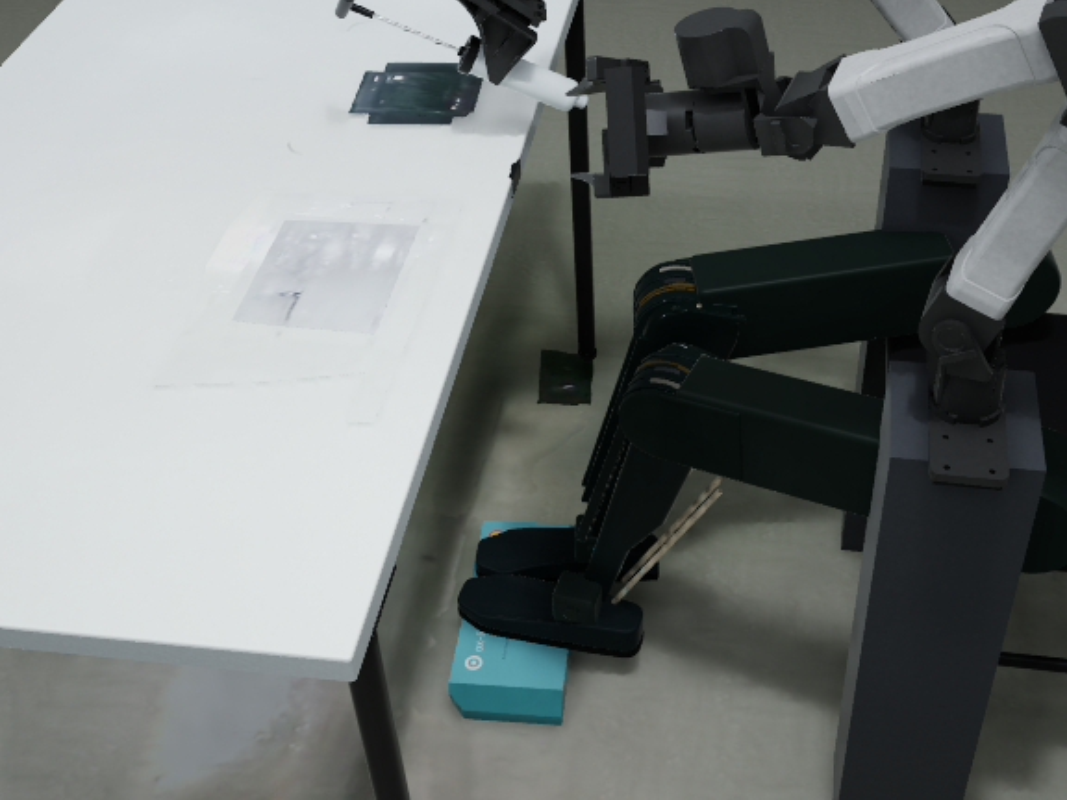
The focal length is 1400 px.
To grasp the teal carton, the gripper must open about 0.11 m.
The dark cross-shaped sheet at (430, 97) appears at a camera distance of 1.69 m.
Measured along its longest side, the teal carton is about 0.16 m.
